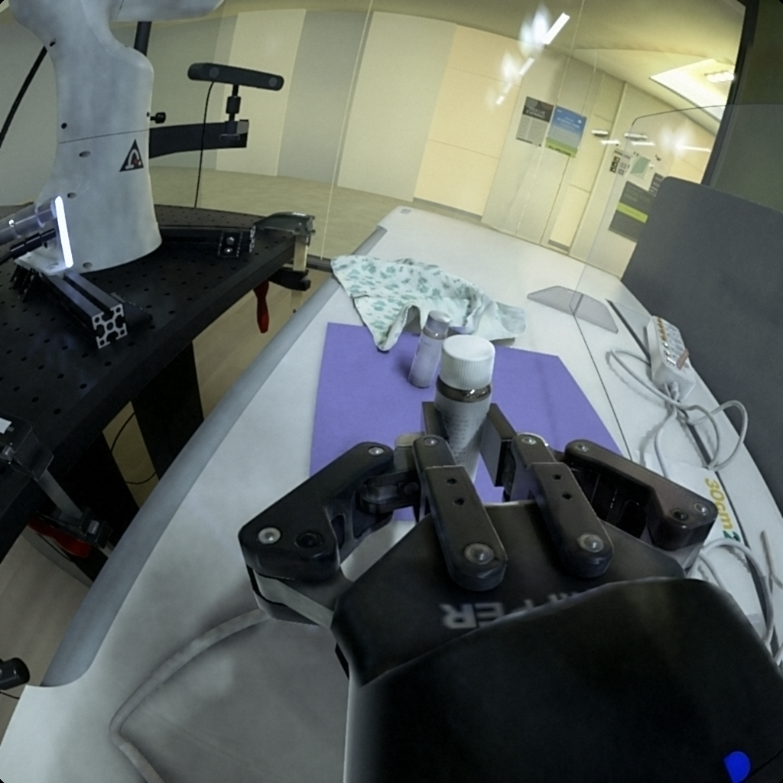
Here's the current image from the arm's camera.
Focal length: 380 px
fingertip approach distance the small bottle at (x=431, y=342) (cm) ... 18.0
the cloth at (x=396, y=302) gripper-relative location (cm; count right and up and forward as positive) ... [-2.3, +0.9, +37.5]
